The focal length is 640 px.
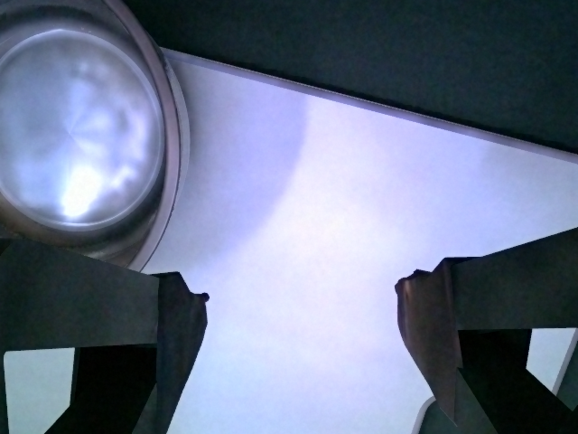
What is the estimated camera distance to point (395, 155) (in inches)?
9.06

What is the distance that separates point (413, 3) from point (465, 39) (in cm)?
2.3

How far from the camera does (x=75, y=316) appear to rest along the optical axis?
0.221ft

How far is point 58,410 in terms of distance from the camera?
27.0cm

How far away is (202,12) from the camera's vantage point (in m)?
0.24

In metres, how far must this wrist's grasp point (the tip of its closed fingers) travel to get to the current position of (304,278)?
0.12

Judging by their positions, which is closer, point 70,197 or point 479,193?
point 479,193

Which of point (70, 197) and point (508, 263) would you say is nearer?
point (508, 263)

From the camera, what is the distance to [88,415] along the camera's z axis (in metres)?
0.09

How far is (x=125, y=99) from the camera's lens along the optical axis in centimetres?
23.9

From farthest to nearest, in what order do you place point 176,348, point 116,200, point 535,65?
point 116,200
point 535,65
point 176,348

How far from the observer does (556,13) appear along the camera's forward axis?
0.724ft

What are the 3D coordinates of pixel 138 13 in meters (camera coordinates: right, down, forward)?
(-0.057, -0.077, 0.242)

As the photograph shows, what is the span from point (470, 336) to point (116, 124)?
0.17m

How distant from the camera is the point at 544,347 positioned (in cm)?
23.5

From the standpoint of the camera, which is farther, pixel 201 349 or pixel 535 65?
pixel 201 349

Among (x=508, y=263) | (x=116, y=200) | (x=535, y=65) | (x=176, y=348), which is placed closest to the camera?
(x=508, y=263)

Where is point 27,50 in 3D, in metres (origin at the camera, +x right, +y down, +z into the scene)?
(-0.098, -0.063, 0.241)

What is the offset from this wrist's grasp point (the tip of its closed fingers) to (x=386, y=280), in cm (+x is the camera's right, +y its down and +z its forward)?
(3.4, 0.8, 11.1)

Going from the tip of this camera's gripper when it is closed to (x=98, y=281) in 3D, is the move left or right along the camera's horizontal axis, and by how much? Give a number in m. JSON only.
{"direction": "left", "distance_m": 0.024}

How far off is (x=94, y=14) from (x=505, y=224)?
166 millimetres

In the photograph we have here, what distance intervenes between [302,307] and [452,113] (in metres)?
0.09

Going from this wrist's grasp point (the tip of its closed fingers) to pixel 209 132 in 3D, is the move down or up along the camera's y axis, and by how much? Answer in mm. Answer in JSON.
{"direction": "up", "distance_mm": 47}

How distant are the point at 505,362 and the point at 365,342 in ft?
0.48

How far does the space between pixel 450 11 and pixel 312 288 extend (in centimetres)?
11.2

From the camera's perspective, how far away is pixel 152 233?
7.56 inches

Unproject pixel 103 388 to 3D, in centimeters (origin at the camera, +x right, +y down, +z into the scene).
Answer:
(-2.8, 2.6, 9.7)
